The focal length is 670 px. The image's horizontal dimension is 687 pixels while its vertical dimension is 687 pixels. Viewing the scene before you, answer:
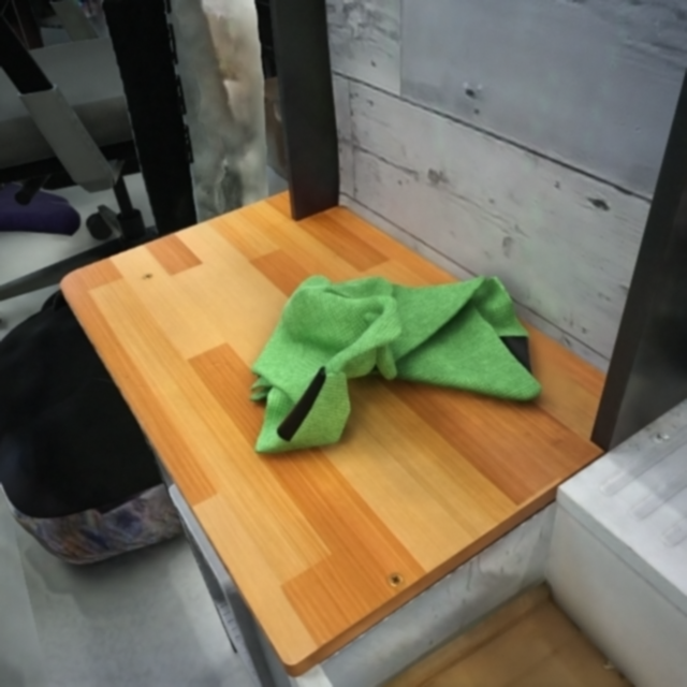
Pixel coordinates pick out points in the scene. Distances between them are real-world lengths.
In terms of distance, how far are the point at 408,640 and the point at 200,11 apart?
0.863 m

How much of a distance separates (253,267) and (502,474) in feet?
0.900

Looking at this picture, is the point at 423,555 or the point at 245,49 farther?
the point at 245,49

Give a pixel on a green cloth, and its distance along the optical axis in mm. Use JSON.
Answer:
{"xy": [423, 335], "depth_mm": 421}

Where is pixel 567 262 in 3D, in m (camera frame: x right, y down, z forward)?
(0.133, -0.048, 0.396)

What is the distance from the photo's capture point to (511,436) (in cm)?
37.4

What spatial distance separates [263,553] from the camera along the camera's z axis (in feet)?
1.086

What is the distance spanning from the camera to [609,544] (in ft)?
1.076

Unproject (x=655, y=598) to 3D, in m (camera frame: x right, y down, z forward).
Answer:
(0.148, 0.121, 0.317)

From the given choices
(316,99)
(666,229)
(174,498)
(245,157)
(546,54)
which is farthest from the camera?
(245,157)

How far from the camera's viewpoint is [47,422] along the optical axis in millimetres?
1009

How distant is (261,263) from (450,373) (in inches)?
8.14

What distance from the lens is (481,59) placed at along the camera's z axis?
392 millimetres

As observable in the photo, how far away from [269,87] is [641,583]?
1846mm

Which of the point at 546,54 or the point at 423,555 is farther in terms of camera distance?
the point at 546,54

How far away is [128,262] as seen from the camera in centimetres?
56.3

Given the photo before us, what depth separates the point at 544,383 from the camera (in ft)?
1.325

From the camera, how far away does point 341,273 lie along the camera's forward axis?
1.702 feet
